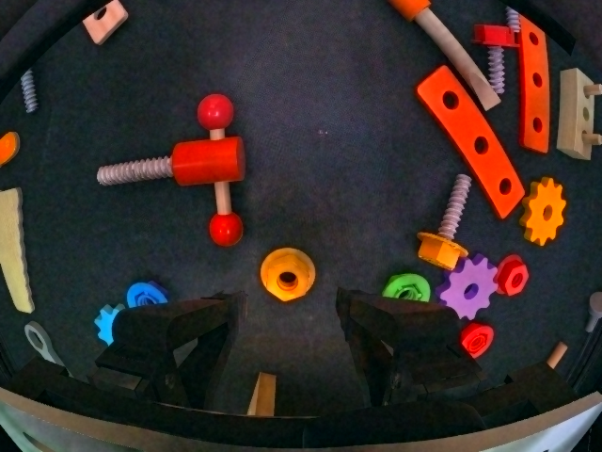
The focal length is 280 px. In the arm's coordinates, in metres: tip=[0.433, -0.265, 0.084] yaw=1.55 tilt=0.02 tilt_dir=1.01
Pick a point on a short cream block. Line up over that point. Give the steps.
Short cream block: at (577, 146)
Spot straight below the gripper: (292, 272)
Offset right in the picture ≈ 0.217 m
Offset up in the picture ≈ 0.100 m
Picture right, in the arm's axes = (cos(yaw), sin(yaw)) = (cos(1.55), sin(1.55)) = (0.021, 1.000)
Picture up, in the arm's axes = (-sin(yaw), cos(yaw)) = (-1.000, 0.021)
Move = offset right * picture right + offset up * picture up = 0.217 * (0.021, 1.000) + 0.100 * (-1.000, 0.021) = (-0.095, 0.219) m
Target = tip + move = (0.433, -0.265) + (-0.095, 0.219) = (0.338, -0.046) m
Distance to move = sqrt((-0.095)^2 + 0.219^2) = 0.239 m
Already lined up (within 0.02 m)? 0.239 >= 0.02, so no
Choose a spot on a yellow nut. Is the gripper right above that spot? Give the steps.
Yellow nut: at (283, 258)
Spot straight below the gripper: (292, 272)
Offset right in the picture ≈ -0.005 m
Offset up in the picture ≈ 0.013 m
Picture right, in the arm's axes = (cos(yaw), sin(yaw)) = (cos(1.55), sin(1.55)) = (0.021, 1.000)
Picture up, in the arm's axes = (-sin(yaw), cos(yaw)) = (-1.000, 0.021)
Move = offset right * picture right + offset up * picture up = -0.005 * (0.021, 1.000) + 0.013 * (-1.000, 0.021) = (-0.013, -0.005) m
Target = tip + move = (0.433, -0.265) + (-0.013, -0.005) = (0.420, -0.270) m
Distance to move = sqrt((-0.013)^2 + (-0.005)^2) = 0.014 m
Lined up (within 0.02 m)? 0.014 < 0.02, so yes
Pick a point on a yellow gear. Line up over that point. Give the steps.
Yellow gear: at (541, 226)
Spot straight below the gripper: (292, 272)
Offset right in the picture ≈ 0.192 m
Offset up in the picture ≈ 0.032 m
Picture right, in the arm's axes = (cos(yaw), sin(yaw)) = (cos(1.55), sin(1.55)) = (0.021, 1.000)
Picture up, in the arm's axes = (-sin(yaw), cos(yaw)) = (-1.000, 0.021)
Move = offset right * picture right + offset up * picture up = 0.192 * (0.021, 1.000) + 0.032 * (-1.000, 0.021) = (-0.028, 0.193) m
Target = tip + move = (0.433, -0.265) + (-0.028, 0.193) = (0.405, -0.072) m
Distance to move = sqrt((-0.028)^2 + 0.193^2) = 0.195 m
Already lined up (within 0.02 m)? 0.195 >= 0.02, so no
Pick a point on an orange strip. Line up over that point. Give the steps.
Orange strip: at (431, 91)
Spot straight below the gripper: (292, 272)
Offset right in the picture ≈ 0.083 m
Offset up in the picture ≈ 0.115 m
Picture right, in the arm's axes = (cos(yaw), sin(yaw)) = (cos(1.55), sin(1.55)) = (0.021, 1.000)
Picture up, in the arm's axes = (-sin(yaw), cos(yaw)) = (-1.000, 0.021)
Move = offset right * picture right + offset up * picture up = 0.083 * (0.021, 1.000) + 0.115 * (-1.000, 0.021) = (-0.113, 0.085) m
Target = tip + move = (0.433, -0.265) + (-0.113, 0.085) = (0.320, -0.180) m
Distance to move = sqrt((-0.113)^2 + 0.085^2) = 0.141 m
Already lined up (within 0.02 m)? 0.141 >= 0.02, so no
